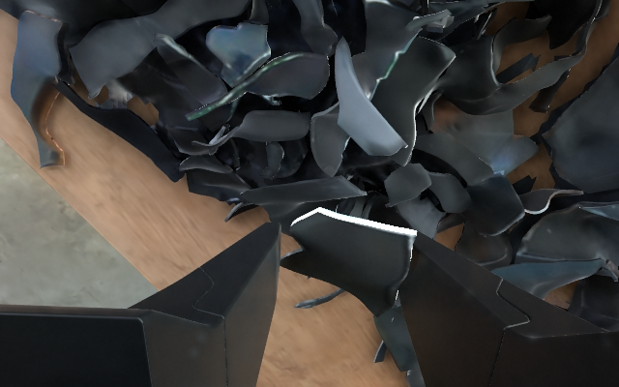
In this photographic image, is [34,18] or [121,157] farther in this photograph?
[121,157]

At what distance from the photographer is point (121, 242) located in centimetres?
22.0

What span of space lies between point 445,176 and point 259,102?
0.307 ft

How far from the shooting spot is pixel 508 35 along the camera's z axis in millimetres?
175

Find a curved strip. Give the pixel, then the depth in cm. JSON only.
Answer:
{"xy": [29, 52], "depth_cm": 17.8}

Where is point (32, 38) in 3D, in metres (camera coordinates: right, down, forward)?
(-0.119, -0.066, 0.173)

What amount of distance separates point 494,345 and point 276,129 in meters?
0.109

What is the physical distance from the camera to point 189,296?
2.52 inches

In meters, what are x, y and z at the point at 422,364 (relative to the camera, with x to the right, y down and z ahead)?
(0.025, 0.037, 0.088)

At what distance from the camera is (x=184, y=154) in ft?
0.647

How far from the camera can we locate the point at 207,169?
194 mm

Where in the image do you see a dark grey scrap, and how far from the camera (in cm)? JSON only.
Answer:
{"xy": [337, 250], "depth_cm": 10.0}

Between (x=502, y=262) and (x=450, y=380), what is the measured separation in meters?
0.155

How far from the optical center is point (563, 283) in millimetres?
203

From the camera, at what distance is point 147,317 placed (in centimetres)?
3.6

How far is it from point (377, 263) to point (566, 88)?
15.4 centimetres

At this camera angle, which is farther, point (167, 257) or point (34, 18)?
point (167, 257)

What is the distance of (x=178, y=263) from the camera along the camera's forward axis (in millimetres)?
225
